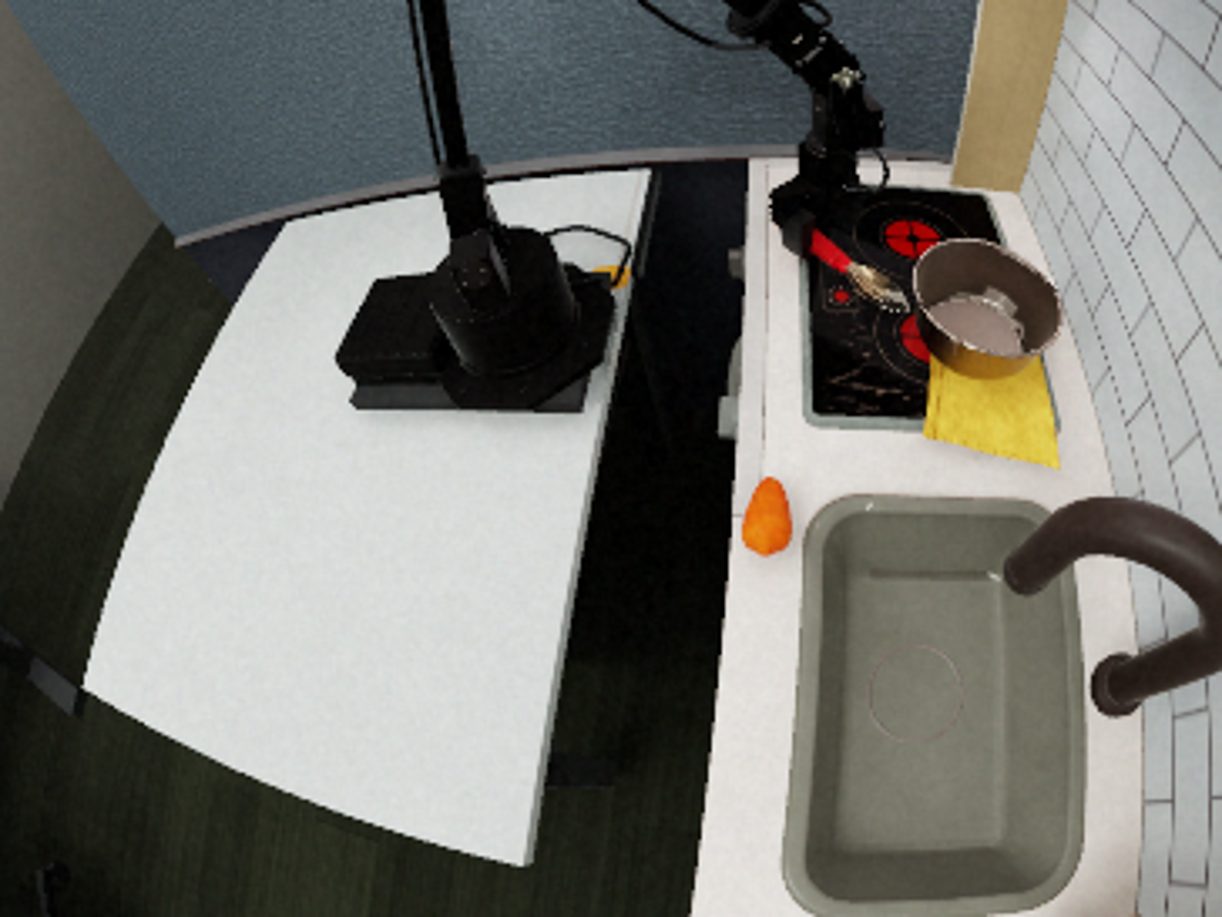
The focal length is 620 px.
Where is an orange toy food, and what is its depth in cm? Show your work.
Pixel: (770, 498)
Edges: (767, 476), (767, 556)
Size in the image = 556 - 476 = 80 px
Real size: about 5.1 cm
Depth = focal length * real size / size in the image = 620 * 5.1 / 80 = 39.5 cm
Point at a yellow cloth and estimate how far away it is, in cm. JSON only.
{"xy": [1005, 421], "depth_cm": 39.5}
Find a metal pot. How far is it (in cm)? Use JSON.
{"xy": [992, 327], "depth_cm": 43.2}
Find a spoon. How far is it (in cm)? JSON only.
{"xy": [820, 246], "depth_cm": 48.8}
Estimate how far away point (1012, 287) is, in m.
0.420
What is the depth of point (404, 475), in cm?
46.8
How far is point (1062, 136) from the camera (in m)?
0.404
